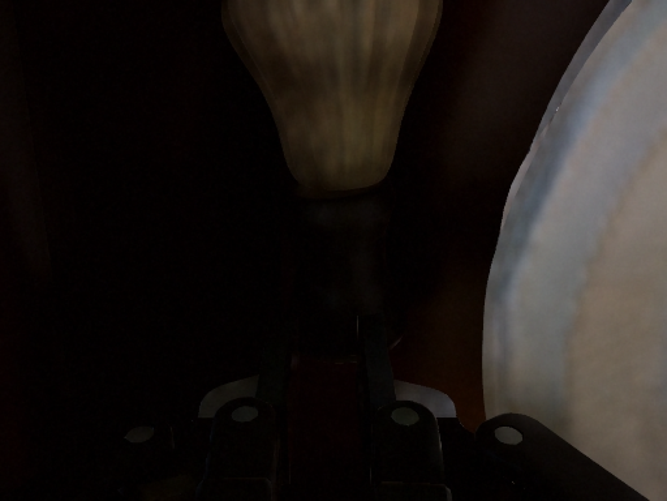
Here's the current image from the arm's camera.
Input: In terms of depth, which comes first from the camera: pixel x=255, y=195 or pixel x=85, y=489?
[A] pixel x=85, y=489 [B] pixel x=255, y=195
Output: [A]
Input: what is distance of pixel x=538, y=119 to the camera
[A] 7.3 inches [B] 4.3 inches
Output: [A]
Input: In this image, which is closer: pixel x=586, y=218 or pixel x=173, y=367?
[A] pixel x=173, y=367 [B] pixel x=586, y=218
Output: [B]
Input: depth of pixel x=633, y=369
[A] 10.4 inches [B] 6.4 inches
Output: [B]
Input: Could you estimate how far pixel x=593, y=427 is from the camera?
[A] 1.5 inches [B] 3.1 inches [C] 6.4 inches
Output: [C]
